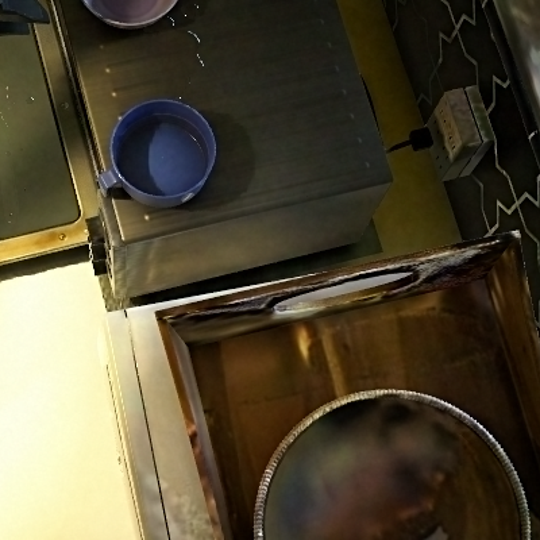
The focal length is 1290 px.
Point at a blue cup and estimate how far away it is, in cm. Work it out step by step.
Pixel: (153, 138)
Opposite edges: (144, 203), (178, 102)
Span in the image = sqrt((178 - 144)^2 + (203 - 102)^2) = 107 px
True span: about 11.0 cm
Distance = focal length * true span / span in the image = 1290 * 11.0 / 107 = 132.6 cm
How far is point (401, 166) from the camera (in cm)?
165.4
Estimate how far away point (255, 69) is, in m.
1.40
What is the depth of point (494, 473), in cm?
119.0
